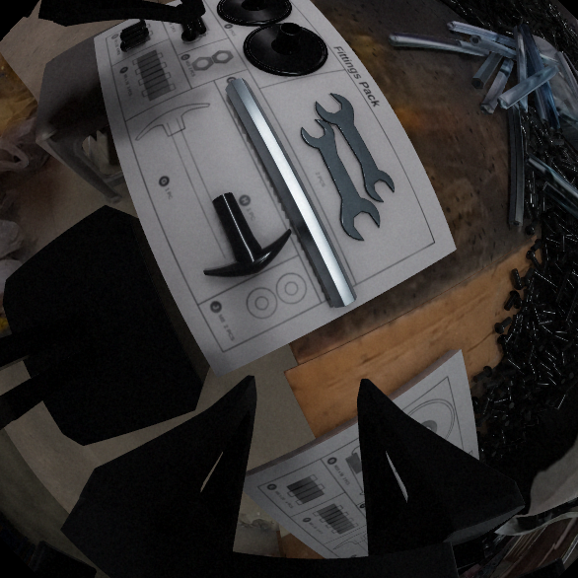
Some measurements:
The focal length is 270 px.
Please identify which of the black t-shaped handle seen at (231, 215) and the point at (464, 398) is nearest the camera. Reply in plain English.
Answer: Comparing how far the black t-shaped handle seen at (231, 215) and the point at (464, 398) are from the camera, the nearer is the black t-shaped handle seen at (231, 215).
Please identify which of the piled tube seen at (521, 91) and the point at (51, 375) is nearest the camera. Reply in plain English.
Answer: Comparing how far the piled tube seen at (521, 91) and the point at (51, 375) are from the camera, the nearer is the piled tube seen at (521, 91).
Please identify which of the disc seen at (243, 4) and the point at (111, 395) is nearest the camera. Reply in plain English.
Answer: Comparing how far the disc seen at (243, 4) and the point at (111, 395) are from the camera, the nearer is the disc seen at (243, 4).
